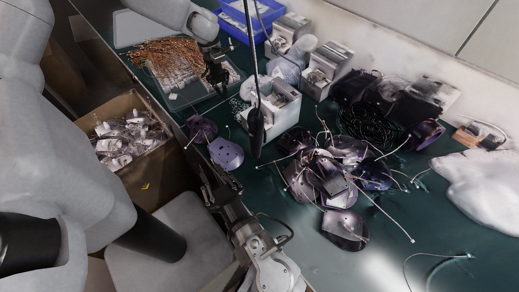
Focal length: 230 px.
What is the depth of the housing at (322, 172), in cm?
67.0
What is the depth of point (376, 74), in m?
0.97
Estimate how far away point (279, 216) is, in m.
0.68
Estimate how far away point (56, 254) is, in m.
0.30
